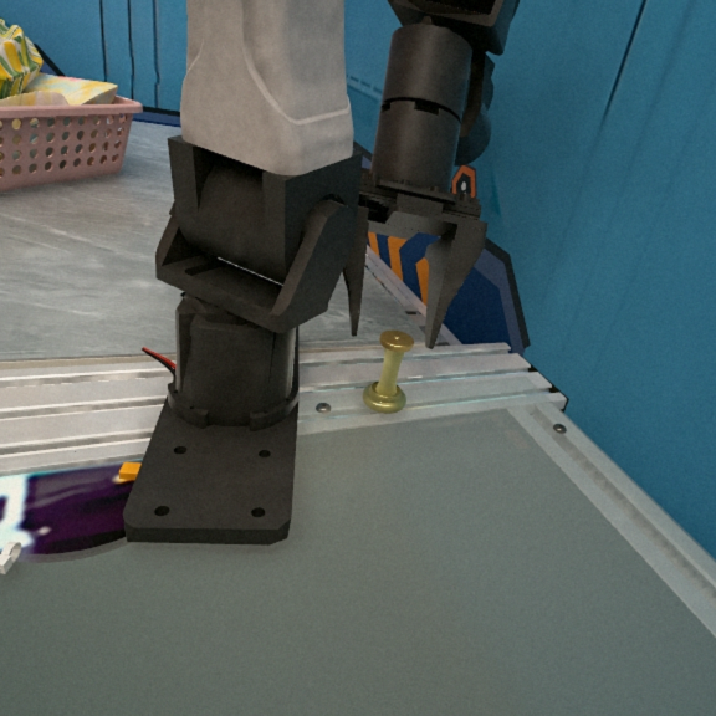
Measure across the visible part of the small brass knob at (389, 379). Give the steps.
Physical size ≈ 5.3 cm
Edges: (379, 412), (404, 333)
Apparent size = sqrt((404 - 379)^2 + (412 - 333)^2) = 83 px
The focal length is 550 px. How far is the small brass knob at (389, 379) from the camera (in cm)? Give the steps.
Distance = focal length * physical size / apparent size = 550 * 5.3 / 83 = 35.1 cm
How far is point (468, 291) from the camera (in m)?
0.55
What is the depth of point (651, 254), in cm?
36.1
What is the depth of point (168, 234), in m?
0.28
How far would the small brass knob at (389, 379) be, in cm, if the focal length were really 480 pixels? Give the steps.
Distance = focal length * physical size / apparent size = 480 * 5.3 / 83 = 30.7 cm
